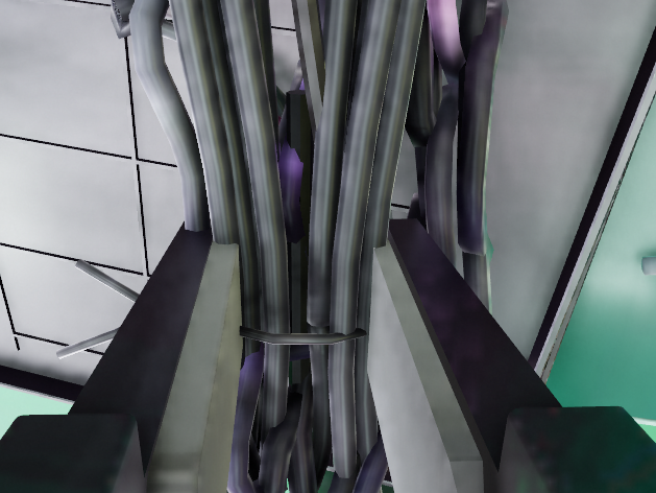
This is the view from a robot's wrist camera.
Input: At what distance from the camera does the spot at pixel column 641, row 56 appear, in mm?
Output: 111
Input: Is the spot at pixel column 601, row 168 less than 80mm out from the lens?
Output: No.
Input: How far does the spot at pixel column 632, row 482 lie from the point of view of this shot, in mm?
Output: 30
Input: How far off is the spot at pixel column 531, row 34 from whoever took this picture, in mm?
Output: 113
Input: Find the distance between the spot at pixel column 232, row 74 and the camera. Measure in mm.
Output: 63
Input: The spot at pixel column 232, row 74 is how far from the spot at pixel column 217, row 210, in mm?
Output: 15
